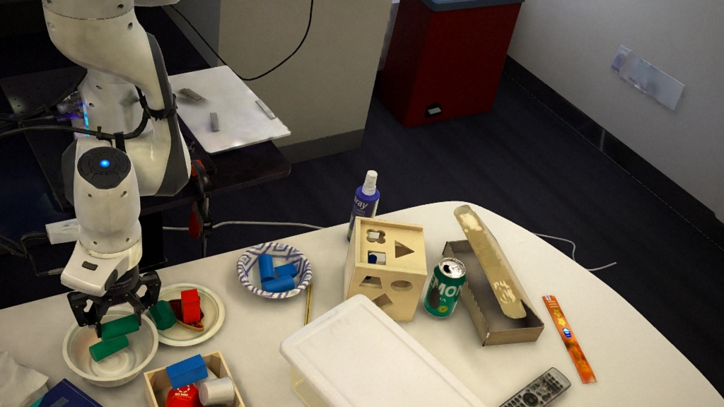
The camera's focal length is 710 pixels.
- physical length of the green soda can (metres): 0.13
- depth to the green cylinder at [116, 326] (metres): 1.16
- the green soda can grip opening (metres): 0.06
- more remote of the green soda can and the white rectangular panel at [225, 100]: white rectangular panel
